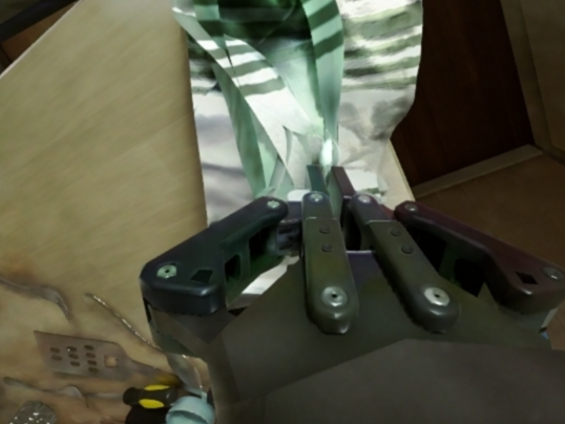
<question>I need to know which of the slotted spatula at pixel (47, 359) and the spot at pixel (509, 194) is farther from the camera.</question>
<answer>spot at pixel (509, 194)</answer>
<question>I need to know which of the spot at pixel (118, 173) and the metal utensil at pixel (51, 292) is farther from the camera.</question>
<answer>metal utensil at pixel (51, 292)</answer>
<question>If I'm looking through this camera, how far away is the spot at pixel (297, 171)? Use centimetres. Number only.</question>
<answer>17.5</answer>
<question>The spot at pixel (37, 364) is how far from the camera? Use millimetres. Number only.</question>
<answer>529</answer>
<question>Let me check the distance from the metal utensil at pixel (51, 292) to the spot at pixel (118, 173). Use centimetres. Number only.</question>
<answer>22.9</answer>
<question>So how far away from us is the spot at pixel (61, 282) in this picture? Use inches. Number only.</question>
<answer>16.1</answer>
